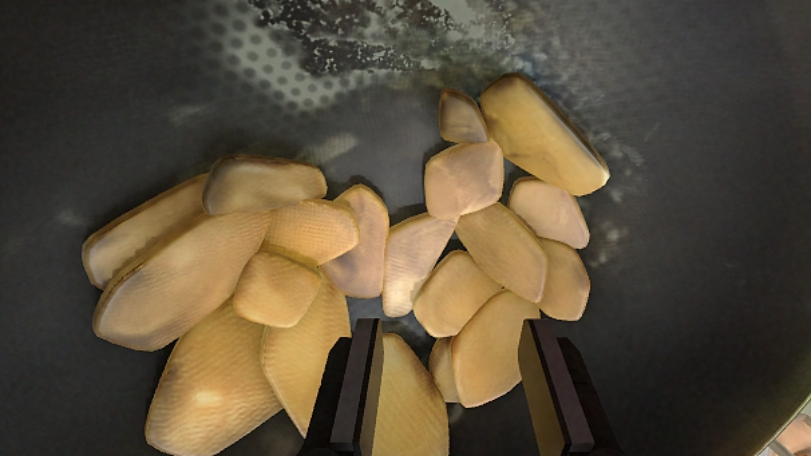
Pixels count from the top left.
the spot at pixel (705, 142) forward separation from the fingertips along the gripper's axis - 6.2 cm
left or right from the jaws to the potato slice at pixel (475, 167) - Right
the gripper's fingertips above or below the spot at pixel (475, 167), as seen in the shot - Below
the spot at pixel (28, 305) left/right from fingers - Left 14.0 cm
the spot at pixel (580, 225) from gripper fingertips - 10.0 cm
